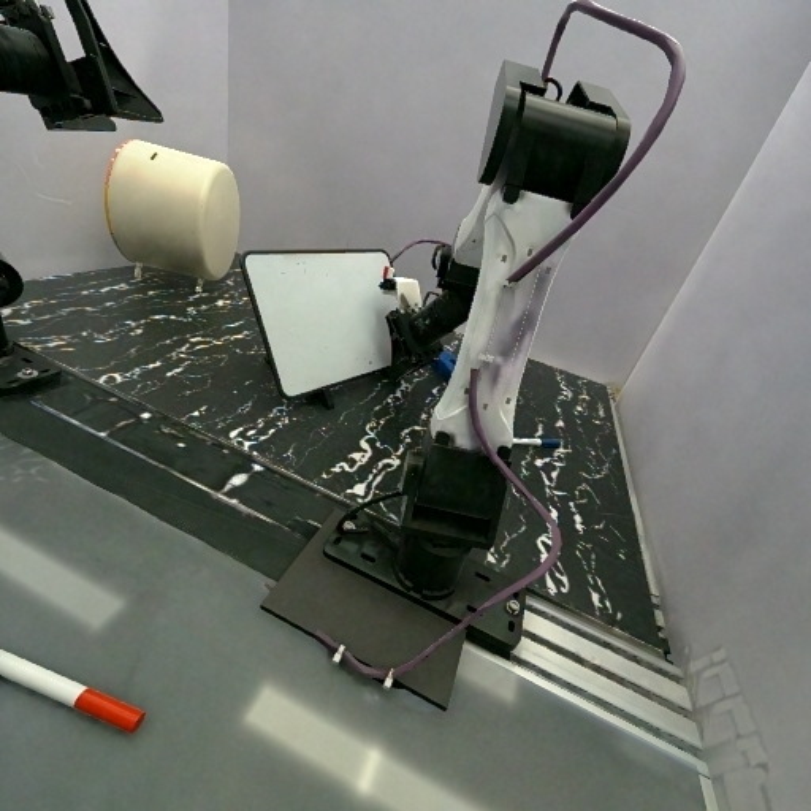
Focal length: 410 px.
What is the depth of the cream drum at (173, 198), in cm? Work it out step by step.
Actual size ≈ 23.0 cm
Edges: (158, 268), (184, 152)
Size in pixels = √((184 - 158)² + (268 - 152)²) = 119 px
Distance = focal length · actual size / size in pixels = 410 · 23.0 / 119 = 79.2 cm
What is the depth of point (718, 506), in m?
0.428
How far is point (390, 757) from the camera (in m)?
0.280
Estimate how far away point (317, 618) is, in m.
0.342
